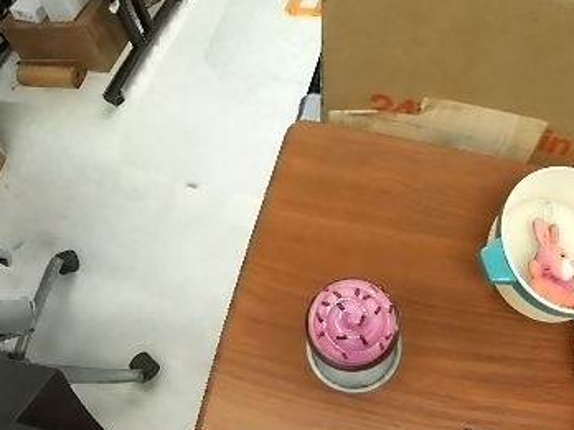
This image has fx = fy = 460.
Operator: Hey, how wide's the pink cupcake (cm)?
Robot: Maybe 5.0 centimetres.
Operator: Give the 3D distance separating the pink plush bunny near x=553, y=271 and the white box near x=61, y=2. I need it in cm.
Robot: ~150.4 centimetres
Operator: Tell me how far into the scene the pink plush bunny sits, measured from the camera. I need it in cm.
Robot: 35.1 centimetres or so.
